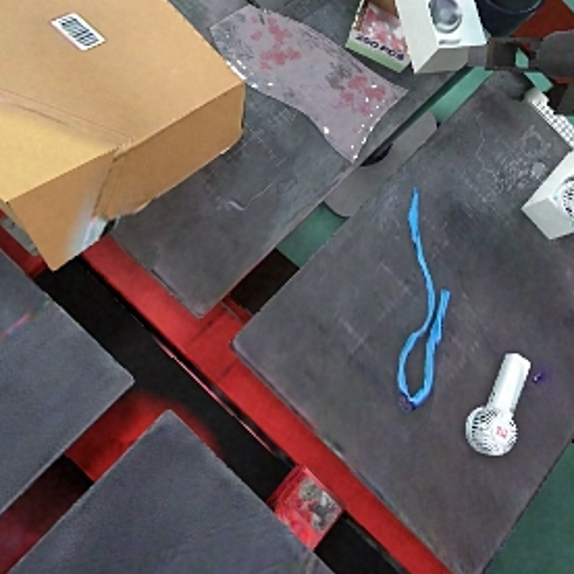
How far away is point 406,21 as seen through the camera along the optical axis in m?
0.667

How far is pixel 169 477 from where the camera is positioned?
2.196 ft

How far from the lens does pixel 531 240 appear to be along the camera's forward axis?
2.740ft

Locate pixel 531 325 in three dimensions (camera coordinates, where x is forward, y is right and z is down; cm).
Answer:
(81.4, 36.3, 5.2)

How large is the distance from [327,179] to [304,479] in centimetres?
39.6

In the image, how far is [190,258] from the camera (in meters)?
0.707

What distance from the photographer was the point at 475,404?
775 mm

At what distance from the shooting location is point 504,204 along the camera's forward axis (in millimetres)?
833

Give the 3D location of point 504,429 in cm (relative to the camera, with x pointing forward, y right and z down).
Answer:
(73.7, 28.9, 18.3)

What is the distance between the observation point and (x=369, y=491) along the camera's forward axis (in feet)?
2.503

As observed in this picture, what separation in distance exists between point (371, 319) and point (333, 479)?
0.217 meters

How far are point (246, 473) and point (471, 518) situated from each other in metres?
0.306

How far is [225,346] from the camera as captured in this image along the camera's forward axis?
743 millimetres
